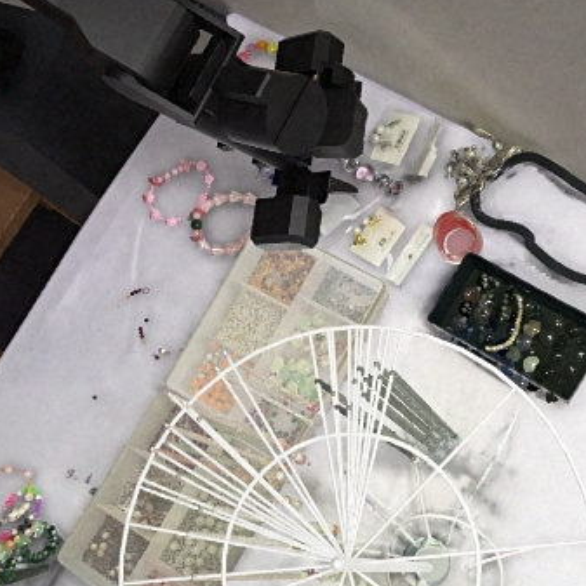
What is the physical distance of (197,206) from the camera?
0.951 metres

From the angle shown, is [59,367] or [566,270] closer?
[566,270]

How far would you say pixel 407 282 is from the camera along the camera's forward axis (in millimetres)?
872

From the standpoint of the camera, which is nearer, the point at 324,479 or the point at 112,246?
the point at 324,479

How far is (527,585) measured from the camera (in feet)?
2.526

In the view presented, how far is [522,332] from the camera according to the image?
82.6cm

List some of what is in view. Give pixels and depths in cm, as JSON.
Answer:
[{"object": "jewellery stand", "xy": [426, 571], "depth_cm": 73.2}, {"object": "black cord necklace", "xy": [472, 188], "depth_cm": 86.3}]

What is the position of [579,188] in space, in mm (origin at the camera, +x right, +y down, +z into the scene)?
(248, -90, 820)

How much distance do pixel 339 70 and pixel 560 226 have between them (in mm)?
244

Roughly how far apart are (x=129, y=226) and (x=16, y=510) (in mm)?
288

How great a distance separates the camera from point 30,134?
1.058 m

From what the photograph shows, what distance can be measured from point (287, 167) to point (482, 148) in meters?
0.193

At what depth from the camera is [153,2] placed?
2.259 ft

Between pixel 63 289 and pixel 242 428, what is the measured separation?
0.401 meters

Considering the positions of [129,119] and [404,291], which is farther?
[129,119]

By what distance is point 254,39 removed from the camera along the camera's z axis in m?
0.990

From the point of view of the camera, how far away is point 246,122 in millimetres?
694

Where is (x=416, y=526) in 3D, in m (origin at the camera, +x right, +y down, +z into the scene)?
(0.105, 0.198, 0.810)
